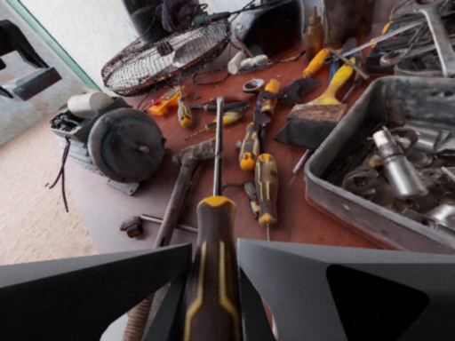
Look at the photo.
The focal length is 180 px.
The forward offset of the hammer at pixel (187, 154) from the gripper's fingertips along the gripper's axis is 18.5 centimeters.
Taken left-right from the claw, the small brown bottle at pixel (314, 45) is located 18.3 centimeters to the right.
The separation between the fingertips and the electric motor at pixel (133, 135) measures 22.4 centimeters.
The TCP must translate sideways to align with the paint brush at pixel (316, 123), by 13.0 centimeters to the right.
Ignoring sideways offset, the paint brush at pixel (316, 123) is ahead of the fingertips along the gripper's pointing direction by 16.1 centimeters.
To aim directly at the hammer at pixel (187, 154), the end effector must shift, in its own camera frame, up.
